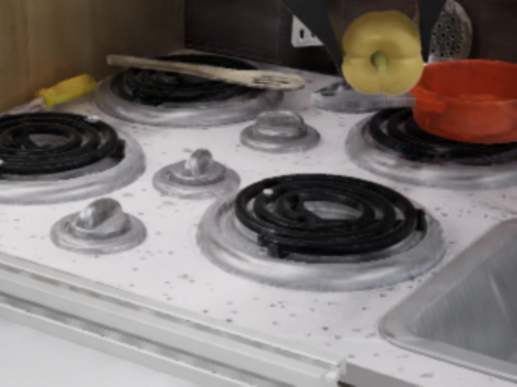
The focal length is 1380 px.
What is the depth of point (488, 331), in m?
0.741
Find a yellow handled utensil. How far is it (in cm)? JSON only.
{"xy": [87, 86], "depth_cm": 99.6}
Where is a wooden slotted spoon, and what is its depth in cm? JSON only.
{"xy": [244, 76], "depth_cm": 97.0}
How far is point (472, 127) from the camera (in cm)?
83.2
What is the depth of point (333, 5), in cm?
77.2
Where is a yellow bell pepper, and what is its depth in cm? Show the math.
Position in the image: (378, 57)
Edges: (382, 12), (382, 94)
Size in pixels = 94 − 12 = 82 px
Actual size ≈ 4.6 cm
Depth = focal length × actual size / size in pixels = 1380 × 4.6 / 82 = 77.4 cm
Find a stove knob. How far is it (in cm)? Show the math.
Position in the image: (195, 169)
Edges: (171, 166), (225, 166)
Size in pixels = 225 − 171 = 54 px
Actual size ≈ 3.3 cm
Depth = focal length × actual size / size in pixels = 1380 × 3.3 / 54 = 84.3 cm
